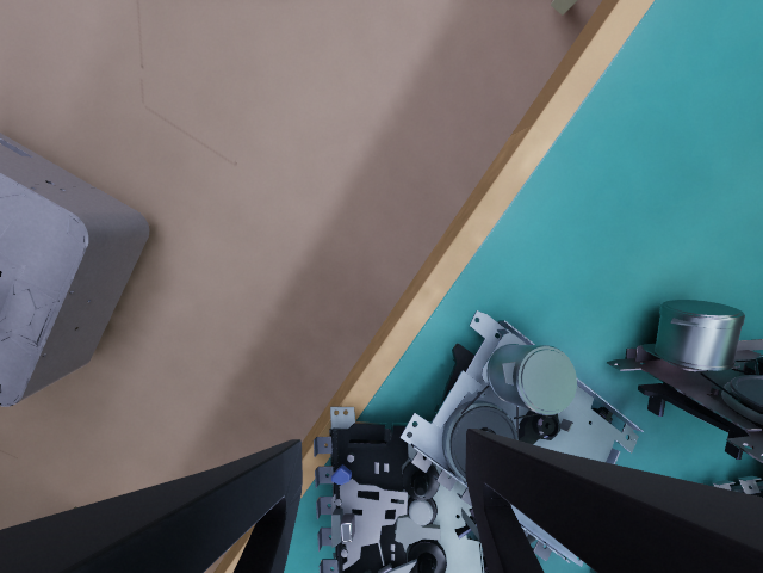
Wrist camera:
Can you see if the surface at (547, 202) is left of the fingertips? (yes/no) no
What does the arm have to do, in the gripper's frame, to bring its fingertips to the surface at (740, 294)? 210 millimeters right, 34 millimeters up and 106 millimeters forward, relative to the hand.
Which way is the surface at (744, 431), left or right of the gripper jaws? Hmm, right.
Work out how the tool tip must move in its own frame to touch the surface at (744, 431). The TCP reaches the surface at (744, 431) after a tool-frame translation of 151 millimeters right, 18 millimeters down and 47 millimeters forward.
